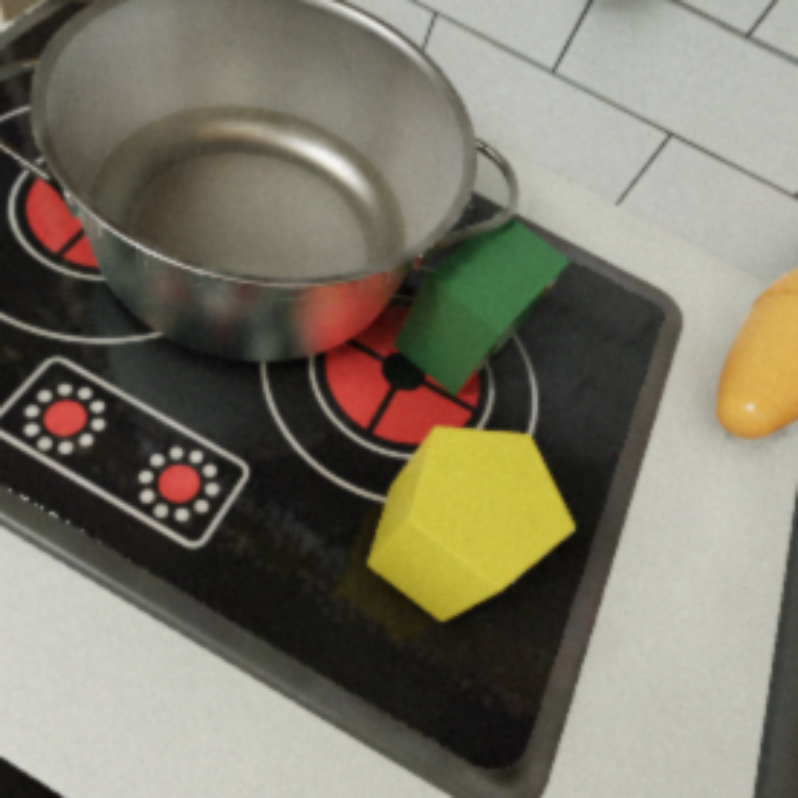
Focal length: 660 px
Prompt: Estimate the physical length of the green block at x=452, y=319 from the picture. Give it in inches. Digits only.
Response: 2.1

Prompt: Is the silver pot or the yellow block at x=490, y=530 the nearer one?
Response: yellow block

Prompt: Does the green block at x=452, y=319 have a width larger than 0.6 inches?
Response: Yep

